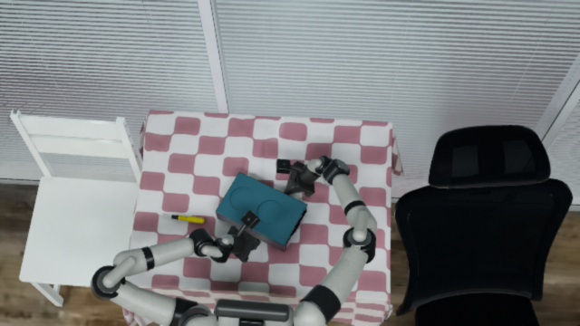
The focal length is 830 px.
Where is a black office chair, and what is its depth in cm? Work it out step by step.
Location: (502, 242)
Endpoints: (396, 225), (560, 225)
Size in pixels = 560 − 396 = 164 px
True size ≈ 51.1 cm
Depth = focal length × true size / size in pixels = 830 × 51.1 / 164 = 258.6 cm
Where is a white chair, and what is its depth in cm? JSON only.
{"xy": [85, 231], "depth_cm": 296.0}
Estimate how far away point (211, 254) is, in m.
2.334
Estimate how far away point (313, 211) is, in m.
2.629
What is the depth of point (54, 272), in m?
2.901
